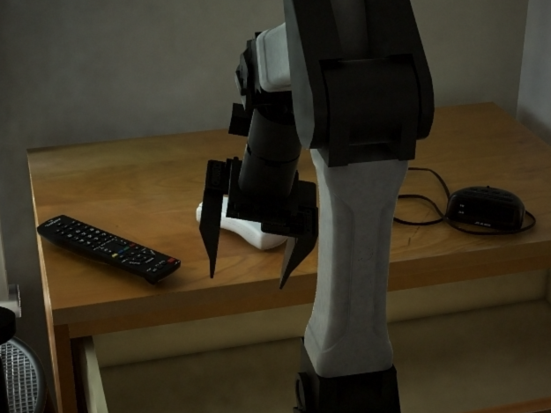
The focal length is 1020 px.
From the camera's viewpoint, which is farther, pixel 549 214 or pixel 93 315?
pixel 549 214

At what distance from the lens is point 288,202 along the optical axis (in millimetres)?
1074

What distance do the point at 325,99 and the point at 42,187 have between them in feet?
2.790

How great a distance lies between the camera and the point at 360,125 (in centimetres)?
72.2

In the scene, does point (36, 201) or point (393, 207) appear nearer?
point (393, 207)

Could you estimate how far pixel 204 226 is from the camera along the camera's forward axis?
1061mm

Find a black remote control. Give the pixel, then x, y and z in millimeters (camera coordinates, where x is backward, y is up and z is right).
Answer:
(108,244), at (-1272, -47, -209)

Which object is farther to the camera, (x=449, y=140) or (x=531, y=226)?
(x=449, y=140)

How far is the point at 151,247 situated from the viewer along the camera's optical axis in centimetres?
131.8

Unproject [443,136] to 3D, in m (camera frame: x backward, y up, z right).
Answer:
(-1.652, 0.115, 0.274)

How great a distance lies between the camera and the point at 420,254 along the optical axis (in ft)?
4.294

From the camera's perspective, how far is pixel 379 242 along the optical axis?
30.66 inches

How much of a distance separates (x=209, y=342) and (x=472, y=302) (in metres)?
0.414

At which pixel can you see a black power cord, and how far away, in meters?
(400, 221), 1.382 meters

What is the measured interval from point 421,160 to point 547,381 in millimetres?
381

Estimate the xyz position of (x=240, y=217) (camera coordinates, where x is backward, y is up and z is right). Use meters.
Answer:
(-1.051, -0.011, -0.036)

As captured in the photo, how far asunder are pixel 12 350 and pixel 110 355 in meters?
0.221

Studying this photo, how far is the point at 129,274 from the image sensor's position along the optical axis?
4.128 feet

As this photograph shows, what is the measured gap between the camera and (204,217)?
1.066 meters
